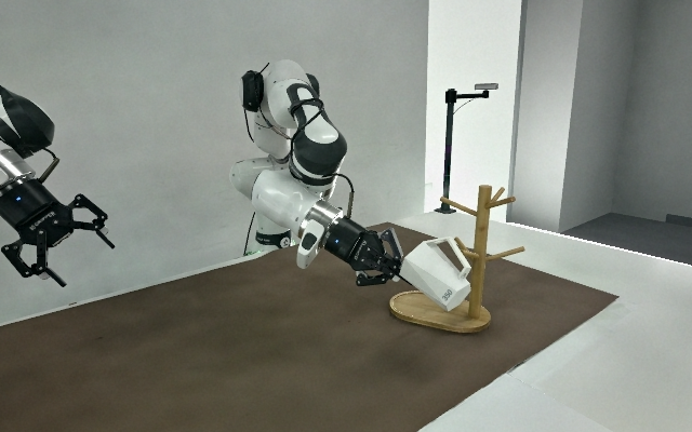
- How far back is pixel <257, 278> relative to the wooden rack located at <473, 322>, as seen by the camera in millimetres?
= 286
- how far away is the white cup located at <430, 267> from the camera in this shot
(in millimetres)
= 740
- Depth check: is pixel <492, 412> in front of pixel <630, 314> from the camera's point of view? Answer yes or no.
= Yes
